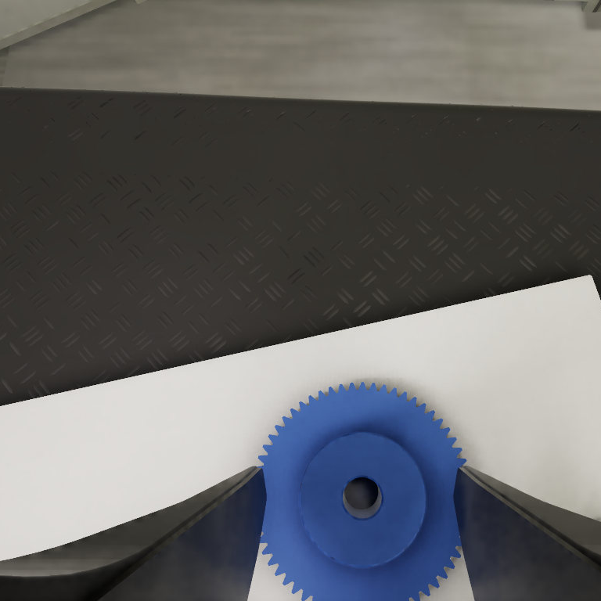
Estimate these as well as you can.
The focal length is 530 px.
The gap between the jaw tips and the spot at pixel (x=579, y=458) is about 7 cm.
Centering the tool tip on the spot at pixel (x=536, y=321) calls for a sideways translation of 6 cm right.
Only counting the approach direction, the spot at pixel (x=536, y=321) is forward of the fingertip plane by 6 cm.
